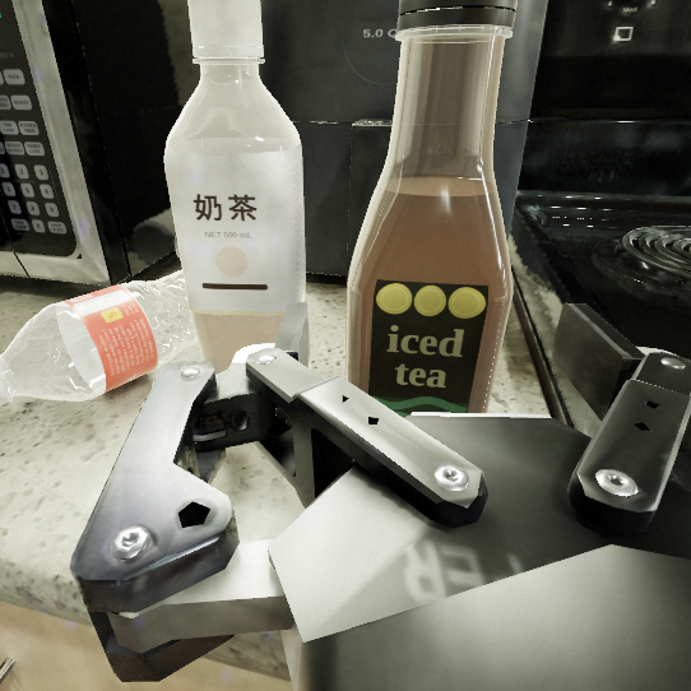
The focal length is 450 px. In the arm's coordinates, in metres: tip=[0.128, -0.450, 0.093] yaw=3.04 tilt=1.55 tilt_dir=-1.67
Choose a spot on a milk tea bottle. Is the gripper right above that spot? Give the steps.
Milk tea bottle: at (255, 256)
Going straight down, the gripper lands at: (409, 448)
Offset right in the image ≈ -0.072 m
Offset up in the image ≈ 0.045 m
Image right, in the arm's axes = (cos(yaw), sin(yaw)) = (cos(3.04), sin(3.04)) = (-0.995, 0.101)
Image up, in the arm's axes = (-sin(yaw), cos(yaw)) = (-0.101, -0.995)
Move = offset right × image right + offset up × image up = -0.072 × (-0.995, 0.101) + 0.045 × (-0.101, -0.995) = (0.067, -0.052) m
Goal = tip + move = (0.128, -0.450) + (0.067, -0.052) = (0.195, -0.502) m
Distance to move = √(0.067² + (-0.052)²) = 0.085 m
Lined up (within 0.02 m)? 0.085 ≥ 0.02, so no
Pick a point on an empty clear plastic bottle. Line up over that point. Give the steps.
Empty clear plastic bottle: at (75, 348)
Going straight down, the gripper lands at: (409, 448)
Offset right in the image ≈ -0.185 m
Offset up in the image ≈ 0.062 m
Image right, in the arm's axes = (cos(yaw), sin(yaw)) = (cos(3.04), sin(3.04)) = (-0.995, 0.101)
Image up, in the arm's axes = (-sin(yaw), cos(yaw)) = (-0.101, -0.995)
Move = offset right × image right + offset up × image up = -0.185 × (-0.995, 0.101) + 0.062 × (-0.101, -0.995) = (0.178, -0.080) m
Goal = tip + move = (0.128, -0.450) + (0.178, -0.080) = (0.306, -0.530) m
Distance to move = √(0.178² + (-0.080)²) = 0.195 m
Lined up before the move (within 0.02 m)? 0.195 ≥ 0.02, so no
